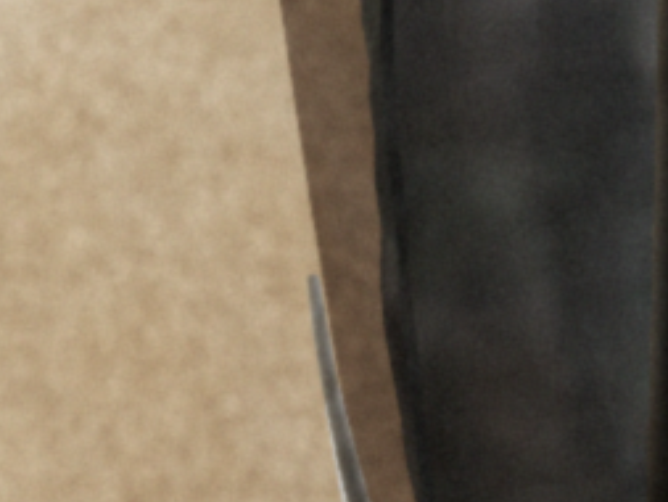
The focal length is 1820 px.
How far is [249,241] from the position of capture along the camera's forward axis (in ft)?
2.12

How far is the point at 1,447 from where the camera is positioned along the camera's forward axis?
0.65 m

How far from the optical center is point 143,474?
25.36 inches

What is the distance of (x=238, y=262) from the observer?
647 mm

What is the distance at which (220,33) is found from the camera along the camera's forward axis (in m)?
0.65

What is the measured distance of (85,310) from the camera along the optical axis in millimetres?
650
